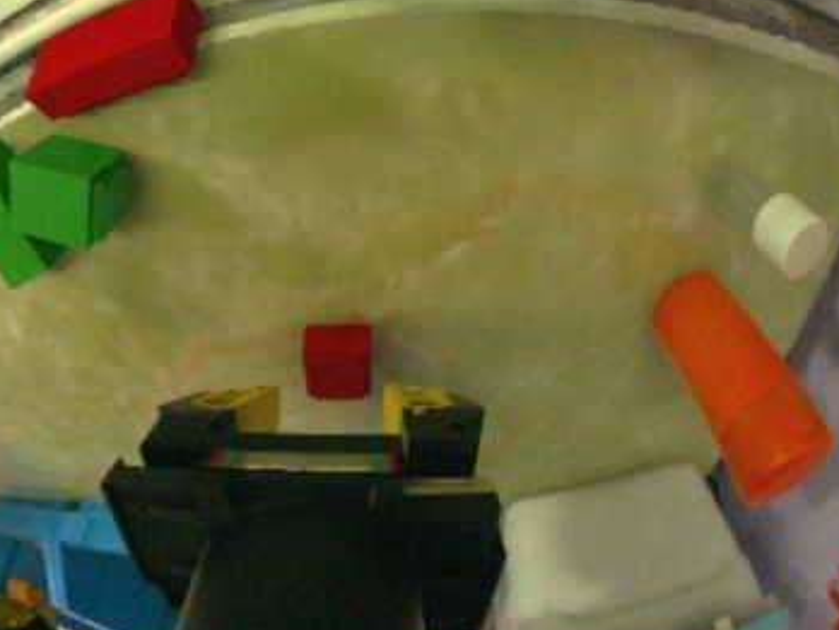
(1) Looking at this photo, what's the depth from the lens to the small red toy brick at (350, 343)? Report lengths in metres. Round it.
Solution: Looks like 0.21 m.
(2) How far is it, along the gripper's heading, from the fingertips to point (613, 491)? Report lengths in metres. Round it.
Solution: It's 0.08 m.
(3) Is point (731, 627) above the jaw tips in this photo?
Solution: No.
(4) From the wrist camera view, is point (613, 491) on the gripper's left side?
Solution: no
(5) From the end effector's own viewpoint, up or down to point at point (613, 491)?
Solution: Shift down.
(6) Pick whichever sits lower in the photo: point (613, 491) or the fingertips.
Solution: In the photo, point (613, 491) appears lower than the fingertips.
